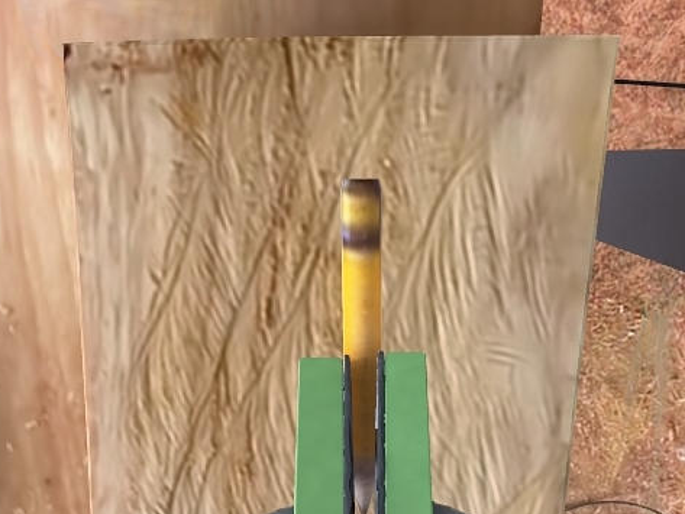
Checking: how far is the surface at (275, 426) from the surface at (429, 258)? Use a full sentence.

The estimated distance from the surface at (429, 258) to the surface at (275, 426) is 84 mm.

I'd like the distance from the camera to the surface at (151, 58). Use a full sentence.

Looking through the camera, the surface at (151, 58) is about 194 mm away.

Give me the direct distance from the surface at (226, 345) to the surface at (482, 461). Use a full sentence.

The surface at (482, 461) lies at a distance from the surface at (226, 345) of about 104 mm.

the camera and the surface at (226, 345) less than 100 mm apart?

nope

camera to the surface at (482, 461) distance pls
Use a full sentence.

In this image, the depth of the surface at (482, 461) is roughly 215 mm.

Taking depth into account, what's the distance between the surface at (151, 58) and the surface at (112, 439)? Use a full sentence.

The straight-line distance between the surface at (151, 58) and the surface at (112, 439) is 139 mm.

What's the depth of the surface at (112, 439) in this frame? Use a full sentence.

From the lens, the surface at (112, 439) is about 218 mm away.

Checking: how far is the surface at (429, 258) from my camera right now? Use a full sentence.

The distance between the lens and the surface at (429, 258) is 203 mm.

